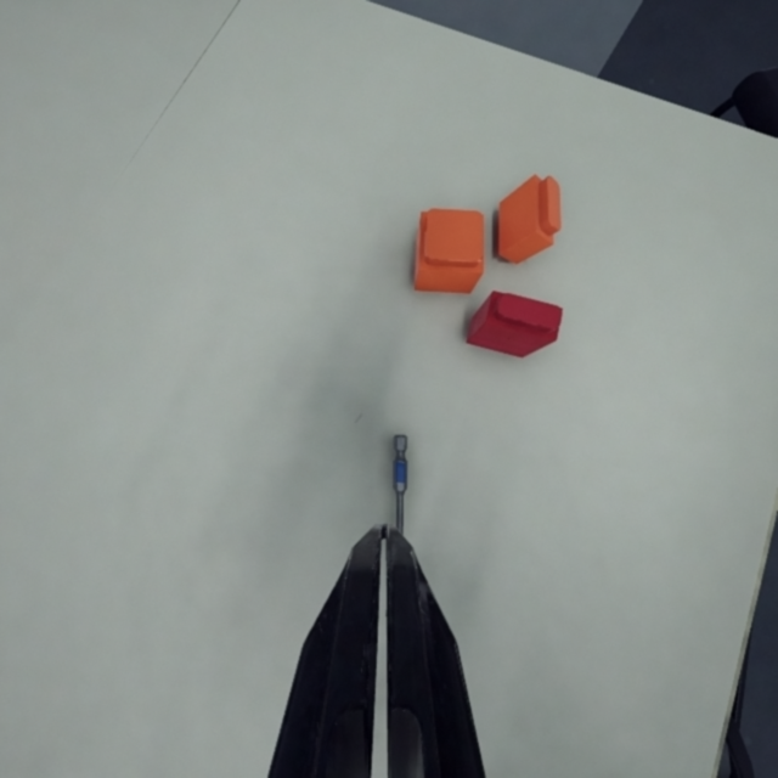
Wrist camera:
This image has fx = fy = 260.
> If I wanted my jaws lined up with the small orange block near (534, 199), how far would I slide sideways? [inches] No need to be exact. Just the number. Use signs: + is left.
-3
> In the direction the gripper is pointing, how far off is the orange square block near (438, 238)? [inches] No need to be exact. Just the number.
2
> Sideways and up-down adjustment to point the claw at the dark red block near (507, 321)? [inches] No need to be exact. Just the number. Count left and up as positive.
[-2, 3]
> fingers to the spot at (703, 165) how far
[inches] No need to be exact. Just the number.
11
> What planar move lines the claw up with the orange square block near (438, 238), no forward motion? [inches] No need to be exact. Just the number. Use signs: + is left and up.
[-1, 4]
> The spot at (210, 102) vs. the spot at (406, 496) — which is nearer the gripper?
spot at (406, 496)
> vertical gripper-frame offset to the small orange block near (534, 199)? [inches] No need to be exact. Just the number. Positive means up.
5
